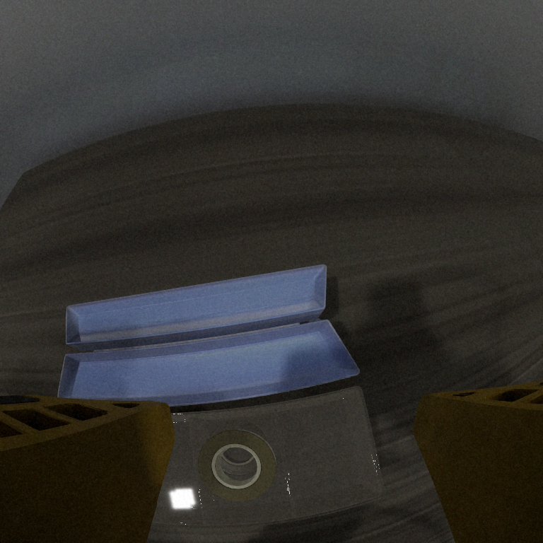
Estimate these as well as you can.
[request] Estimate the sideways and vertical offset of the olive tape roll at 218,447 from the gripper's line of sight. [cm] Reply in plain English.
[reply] 4.5 cm left and 8.7 cm down in the gripper's own frame.
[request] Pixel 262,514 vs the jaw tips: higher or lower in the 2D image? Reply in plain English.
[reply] Pixel 262,514 is lower in the 2D image.
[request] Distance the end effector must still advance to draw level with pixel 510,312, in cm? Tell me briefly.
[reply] Still 21.1 cm.
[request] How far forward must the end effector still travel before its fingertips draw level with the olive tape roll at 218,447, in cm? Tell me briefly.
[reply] Something like 8.5 cm.
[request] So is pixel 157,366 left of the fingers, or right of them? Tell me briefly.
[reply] Left, no doubt.
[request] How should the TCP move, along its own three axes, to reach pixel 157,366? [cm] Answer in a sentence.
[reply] Measured from the fingertips in gripper coordinates, pixel 157,366 lies 10.5 cm left, 4.9 cm down and 13.7 cm forward.
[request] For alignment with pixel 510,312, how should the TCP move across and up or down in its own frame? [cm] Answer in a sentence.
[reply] To center pixel 510,312 on the tool axis, the gripper moves 33.8 cm right and 3.4 cm down.
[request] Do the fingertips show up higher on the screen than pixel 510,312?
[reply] No.
